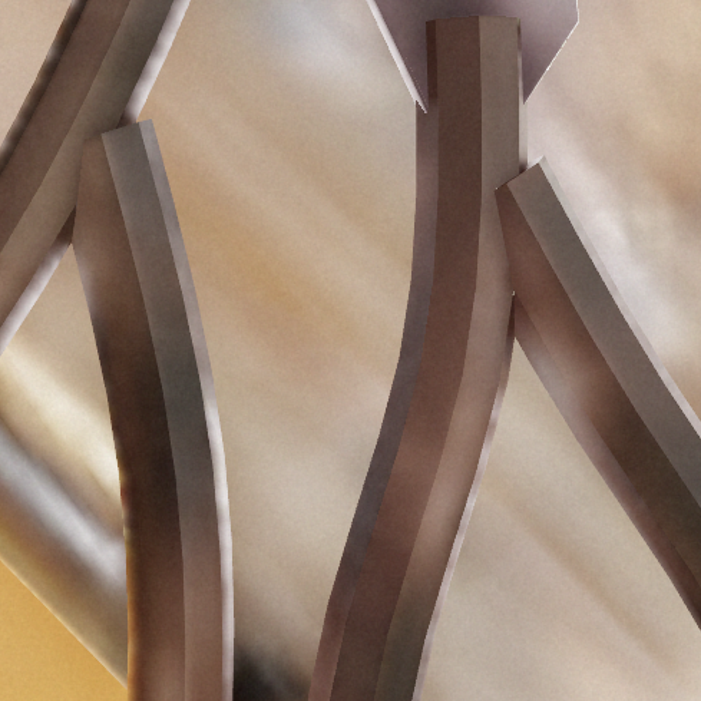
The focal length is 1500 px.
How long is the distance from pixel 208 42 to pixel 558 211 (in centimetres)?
7.3

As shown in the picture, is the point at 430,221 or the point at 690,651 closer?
the point at 430,221

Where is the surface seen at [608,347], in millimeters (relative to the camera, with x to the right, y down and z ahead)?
(17, 0, 98)

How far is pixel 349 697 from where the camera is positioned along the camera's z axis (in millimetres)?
98

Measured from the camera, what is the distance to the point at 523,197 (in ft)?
0.320

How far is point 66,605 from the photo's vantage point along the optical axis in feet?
0.358

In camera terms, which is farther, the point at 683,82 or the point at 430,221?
the point at 683,82

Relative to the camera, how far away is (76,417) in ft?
0.362

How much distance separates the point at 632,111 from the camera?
157mm

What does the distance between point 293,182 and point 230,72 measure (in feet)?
0.045

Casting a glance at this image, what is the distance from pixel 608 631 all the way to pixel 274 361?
1.69 inches

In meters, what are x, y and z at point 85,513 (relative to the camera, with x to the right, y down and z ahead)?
(-0.019, 0.012, 0.109)

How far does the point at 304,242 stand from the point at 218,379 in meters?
0.033

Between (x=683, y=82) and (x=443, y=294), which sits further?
(x=683, y=82)

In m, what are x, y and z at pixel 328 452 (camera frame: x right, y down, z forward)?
(-0.002, 0.009, 0.134)

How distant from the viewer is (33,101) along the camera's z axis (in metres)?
0.102

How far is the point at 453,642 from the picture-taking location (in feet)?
0.409

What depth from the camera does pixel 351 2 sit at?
15.9cm

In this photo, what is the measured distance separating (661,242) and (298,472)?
0.171 feet

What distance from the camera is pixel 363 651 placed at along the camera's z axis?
0.322 ft
